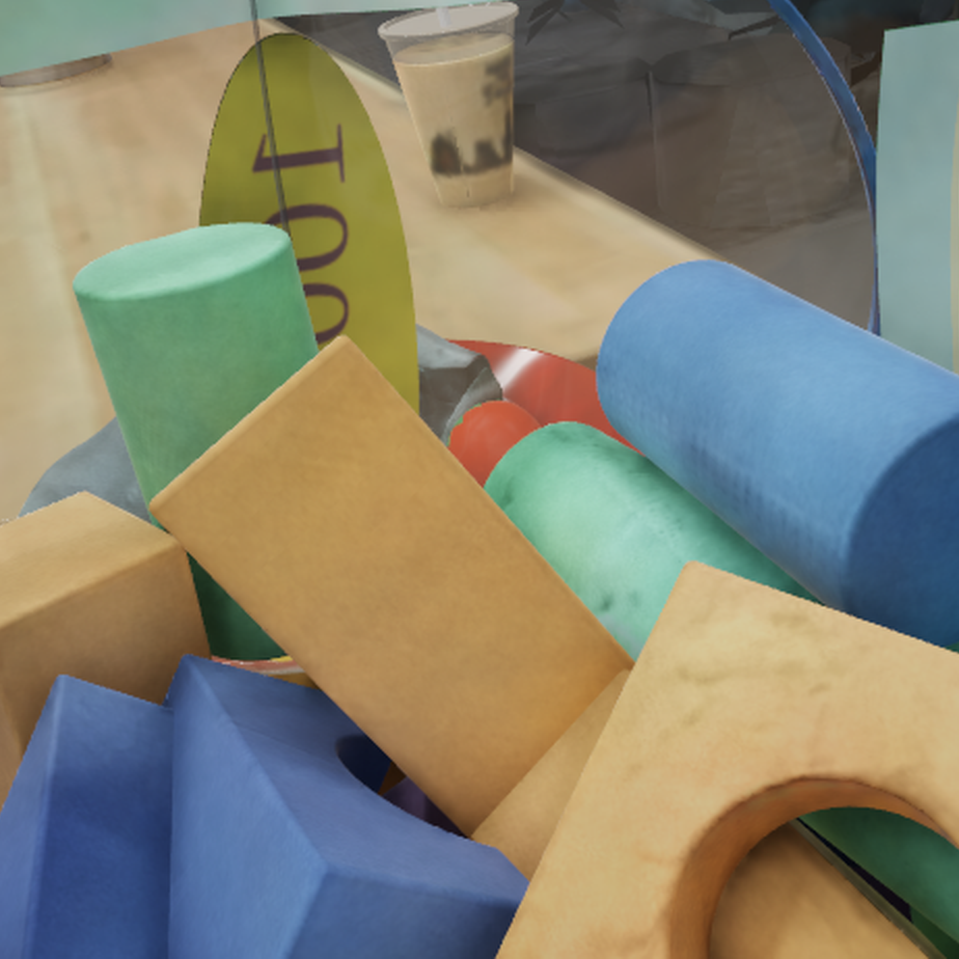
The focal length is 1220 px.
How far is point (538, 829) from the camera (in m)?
0.181
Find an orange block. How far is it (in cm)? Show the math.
Pixel: (372, 484)
Endpoints: (244, 419), (547, 750)
Size in pixels = sqrt((547 - 244)**2 + (750 - 419)**2) = 449 px
True size ~ 6.7 cm
Distance = focal length * true size / size in pixels = 1220 * 6.7 / 449 = 18.2 cm
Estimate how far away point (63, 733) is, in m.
0.192
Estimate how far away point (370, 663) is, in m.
0.178
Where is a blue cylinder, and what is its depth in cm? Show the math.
Pixel: (935, 530)
Endpoints: (770, 560), (879, 336)
Size in pixels = sqrt((879 - 770)**2 + (560 - 336)**2) = 249 px
True size ~ 3.7 cm
Distance = focal length * true size / size in pixels = 1220 * 3.7 / 249 = 18.1 cm
